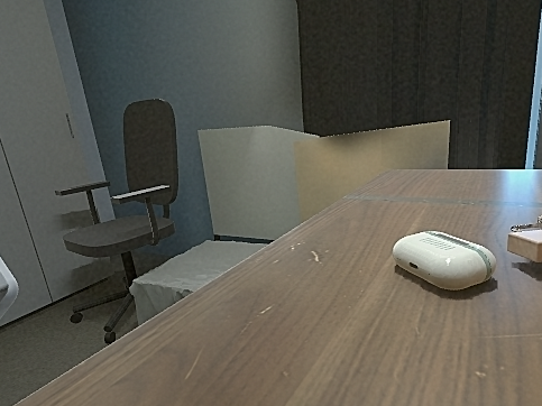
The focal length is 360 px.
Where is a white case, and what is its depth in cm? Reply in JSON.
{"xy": [415, 257], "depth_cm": 22.3}
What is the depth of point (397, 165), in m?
1.696
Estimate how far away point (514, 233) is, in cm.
23.4
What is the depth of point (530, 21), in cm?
135.5
